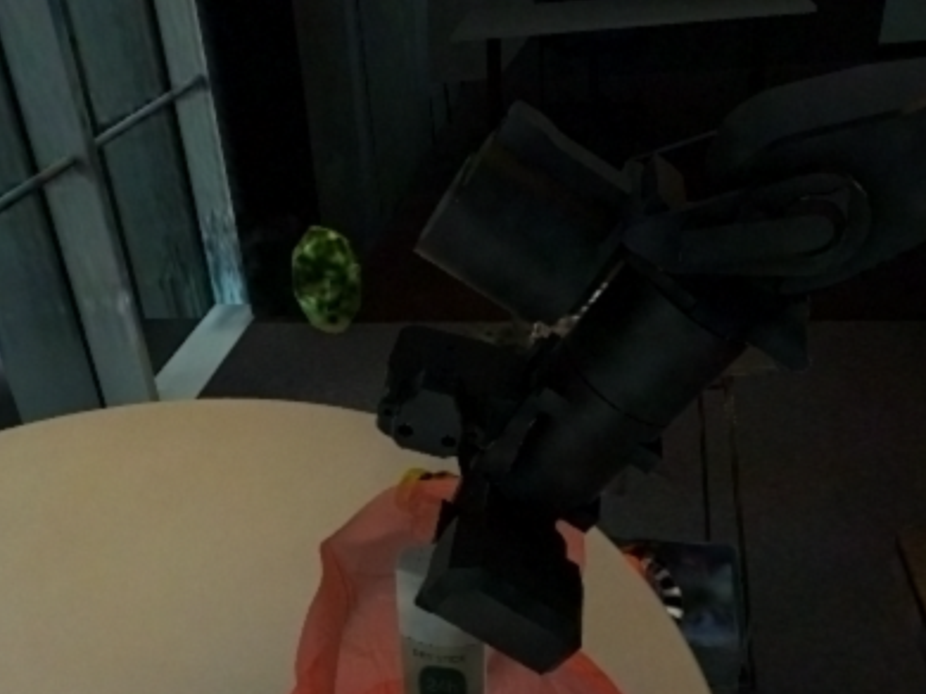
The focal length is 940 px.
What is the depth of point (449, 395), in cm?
36.7
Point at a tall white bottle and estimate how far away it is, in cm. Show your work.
Position in the image: (461, 688)
Endpoints: (404, 685), (486, 685)
Size in the image = 486 - 404 = 82 px
Actual size ≈ 4.5 cm
Distance = focal length * actual size / size in the image = 940 * 4.5 / 82 = 51.6 cm
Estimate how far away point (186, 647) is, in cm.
69.0
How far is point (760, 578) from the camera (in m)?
2.17
